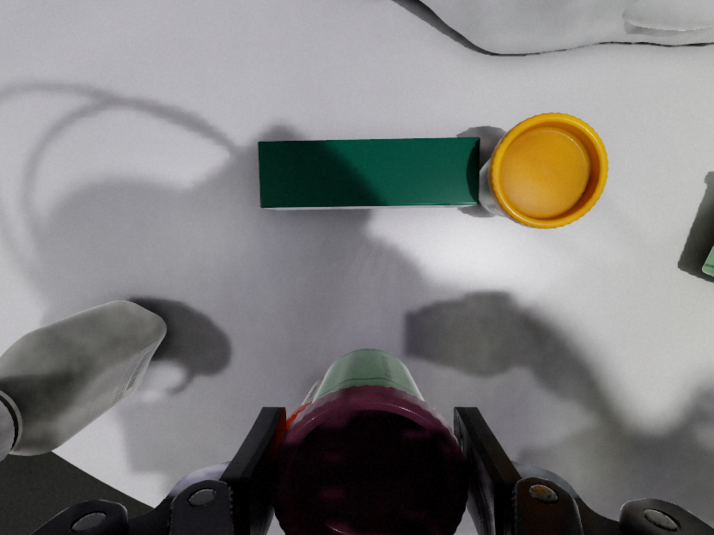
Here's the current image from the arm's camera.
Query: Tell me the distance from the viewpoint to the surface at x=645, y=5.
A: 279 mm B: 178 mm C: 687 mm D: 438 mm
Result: B
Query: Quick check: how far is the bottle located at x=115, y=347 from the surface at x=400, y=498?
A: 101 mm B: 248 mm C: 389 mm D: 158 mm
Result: D
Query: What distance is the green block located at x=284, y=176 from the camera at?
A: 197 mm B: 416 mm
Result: A
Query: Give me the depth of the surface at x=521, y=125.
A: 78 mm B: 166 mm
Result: B
